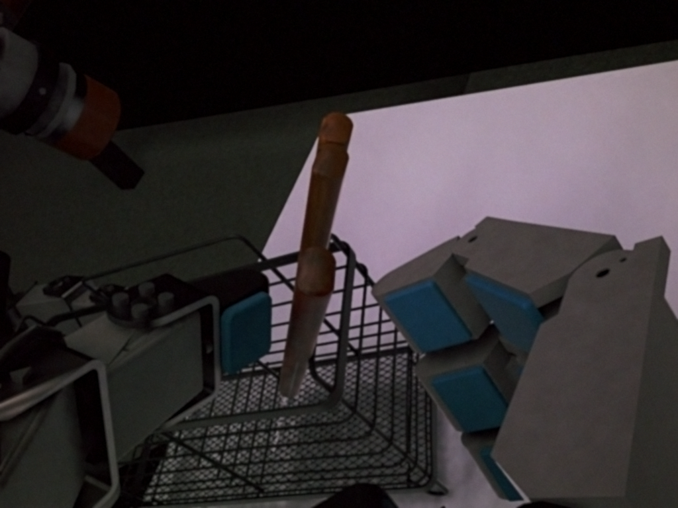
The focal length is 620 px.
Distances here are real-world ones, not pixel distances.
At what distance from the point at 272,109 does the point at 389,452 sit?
186.4 centimetres

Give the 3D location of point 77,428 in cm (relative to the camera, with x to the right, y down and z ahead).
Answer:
(-6.0, 4.0, 14.4)

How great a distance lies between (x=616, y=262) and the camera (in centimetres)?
12.3

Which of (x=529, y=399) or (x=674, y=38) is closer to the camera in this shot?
(x=529, y=399)

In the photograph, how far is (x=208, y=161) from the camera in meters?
2.083

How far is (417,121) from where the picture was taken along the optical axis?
513 mm

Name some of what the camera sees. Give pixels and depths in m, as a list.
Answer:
- black wire utensil holder (197, 423): 0.261 m

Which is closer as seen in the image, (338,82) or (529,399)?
(529,399)

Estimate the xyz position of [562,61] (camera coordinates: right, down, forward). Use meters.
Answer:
(0.544, -0.470, 1.519)

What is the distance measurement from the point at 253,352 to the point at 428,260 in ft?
0.194

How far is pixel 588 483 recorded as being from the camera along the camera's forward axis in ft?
0.275

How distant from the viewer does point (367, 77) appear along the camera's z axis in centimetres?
154.8

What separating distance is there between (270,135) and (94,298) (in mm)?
1639

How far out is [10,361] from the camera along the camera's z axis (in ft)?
0.435

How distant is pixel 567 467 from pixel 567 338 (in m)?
0.030

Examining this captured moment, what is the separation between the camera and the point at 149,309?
0.524 feet

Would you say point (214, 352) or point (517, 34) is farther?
point (517, 34)

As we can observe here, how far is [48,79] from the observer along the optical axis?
48.2 cm
